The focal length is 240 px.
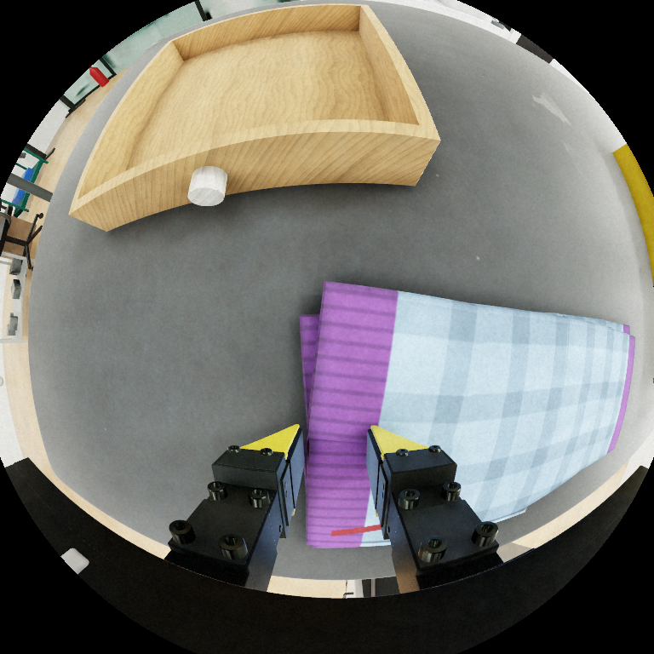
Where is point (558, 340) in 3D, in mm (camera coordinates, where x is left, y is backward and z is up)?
(-138, -97, -8)

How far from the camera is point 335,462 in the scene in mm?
101

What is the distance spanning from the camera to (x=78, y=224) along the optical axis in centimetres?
11.7

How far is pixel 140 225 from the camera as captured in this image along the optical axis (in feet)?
0.376

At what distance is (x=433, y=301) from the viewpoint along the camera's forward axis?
9.9 cm

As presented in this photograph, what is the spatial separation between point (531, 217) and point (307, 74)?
18.9cm

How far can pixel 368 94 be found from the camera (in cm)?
10.8

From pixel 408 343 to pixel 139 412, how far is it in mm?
160

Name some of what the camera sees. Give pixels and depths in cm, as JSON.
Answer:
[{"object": "box", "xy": [329, 107], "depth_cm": 10.8}]

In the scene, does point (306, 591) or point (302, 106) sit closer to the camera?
point (302, 106)

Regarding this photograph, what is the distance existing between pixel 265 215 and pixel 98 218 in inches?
4.66

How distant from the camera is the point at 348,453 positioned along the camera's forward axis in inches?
3.99

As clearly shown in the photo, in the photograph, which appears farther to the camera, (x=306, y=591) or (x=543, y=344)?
(x=306, y=591)

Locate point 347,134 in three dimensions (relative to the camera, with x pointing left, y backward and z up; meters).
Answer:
(-0.008, -0.074, 0.075)

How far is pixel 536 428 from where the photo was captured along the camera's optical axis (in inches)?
3.83

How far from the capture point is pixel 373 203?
11.1cm

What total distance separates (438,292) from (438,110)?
0.140 metres

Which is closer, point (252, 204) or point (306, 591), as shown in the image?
point (252, 204)
